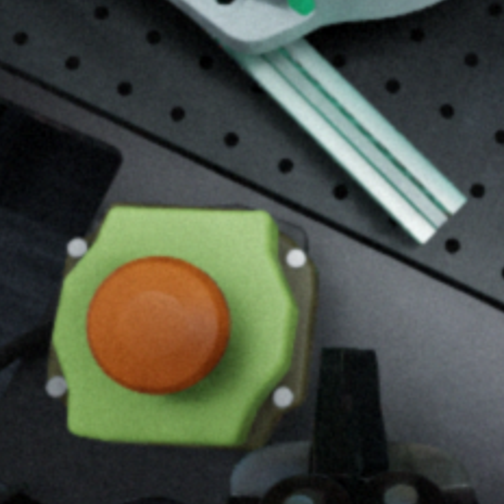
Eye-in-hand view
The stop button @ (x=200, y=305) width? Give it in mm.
86
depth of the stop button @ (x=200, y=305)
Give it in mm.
196
